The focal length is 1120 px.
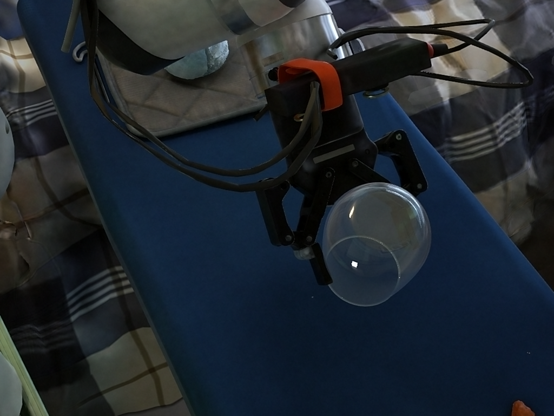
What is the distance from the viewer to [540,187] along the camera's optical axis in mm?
1763

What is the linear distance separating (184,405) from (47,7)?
0.61 metres

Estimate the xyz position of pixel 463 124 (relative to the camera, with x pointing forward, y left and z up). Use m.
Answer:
(1.646, -0.274, 0.123)

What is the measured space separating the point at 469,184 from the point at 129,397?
0.59m

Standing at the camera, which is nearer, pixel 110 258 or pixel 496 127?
pixel 110 258

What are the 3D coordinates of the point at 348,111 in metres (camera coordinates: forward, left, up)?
(0.950, -0.061, 0.082)

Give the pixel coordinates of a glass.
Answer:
(389, 238)

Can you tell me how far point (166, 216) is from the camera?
114.4cm

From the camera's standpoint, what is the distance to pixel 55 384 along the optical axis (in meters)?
1.51

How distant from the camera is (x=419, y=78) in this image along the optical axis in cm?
162.7

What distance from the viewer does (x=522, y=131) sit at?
168.2cm

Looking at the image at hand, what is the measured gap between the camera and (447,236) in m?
1.10

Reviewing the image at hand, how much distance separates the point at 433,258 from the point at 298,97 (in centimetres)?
28.4

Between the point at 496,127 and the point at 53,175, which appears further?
the point at 496,127

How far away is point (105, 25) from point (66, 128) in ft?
1.40

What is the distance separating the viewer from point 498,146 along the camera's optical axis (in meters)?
1.66

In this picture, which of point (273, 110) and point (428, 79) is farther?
point (428, 79)

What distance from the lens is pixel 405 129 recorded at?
1.21m
